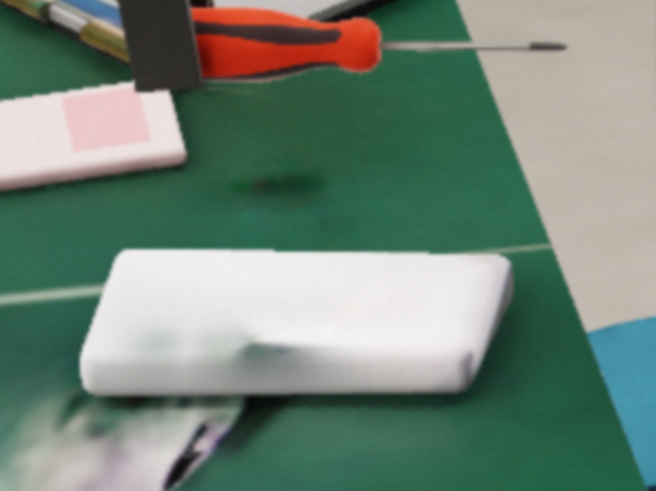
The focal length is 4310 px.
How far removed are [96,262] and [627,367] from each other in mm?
860

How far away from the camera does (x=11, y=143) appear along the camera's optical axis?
1668mm

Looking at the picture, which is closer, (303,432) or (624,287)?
(303,432)

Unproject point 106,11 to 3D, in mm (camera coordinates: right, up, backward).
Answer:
(-91, 96, -1760)

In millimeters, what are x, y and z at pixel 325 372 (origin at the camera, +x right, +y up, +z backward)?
(-1, -44, -1494)

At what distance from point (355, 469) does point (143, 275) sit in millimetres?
131

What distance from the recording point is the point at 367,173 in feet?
5.416

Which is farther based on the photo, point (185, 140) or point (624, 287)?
point (624, 287)

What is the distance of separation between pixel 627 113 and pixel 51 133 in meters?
1.701

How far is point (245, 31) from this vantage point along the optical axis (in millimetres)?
1495

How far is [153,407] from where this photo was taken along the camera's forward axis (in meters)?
1.501

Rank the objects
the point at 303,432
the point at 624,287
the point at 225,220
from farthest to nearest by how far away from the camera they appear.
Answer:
the point at 624,287
the point at 225,220
the point at 303,432

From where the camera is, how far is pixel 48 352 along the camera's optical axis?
5.048 ft

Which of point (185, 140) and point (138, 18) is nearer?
point (138, 18)

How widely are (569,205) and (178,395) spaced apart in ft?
5.648

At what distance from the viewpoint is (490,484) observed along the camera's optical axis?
1445mm

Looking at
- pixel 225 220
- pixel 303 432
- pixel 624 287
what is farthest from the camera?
pixel 624 287

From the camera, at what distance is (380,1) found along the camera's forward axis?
1.779 metres

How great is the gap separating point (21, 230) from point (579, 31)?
1.887m

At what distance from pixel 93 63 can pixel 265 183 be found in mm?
133

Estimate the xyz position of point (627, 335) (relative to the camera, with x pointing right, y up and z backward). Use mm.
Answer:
(170, -51, -2449)

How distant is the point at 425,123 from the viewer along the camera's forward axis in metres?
1.686

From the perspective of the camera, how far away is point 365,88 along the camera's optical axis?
171.6 centimetres
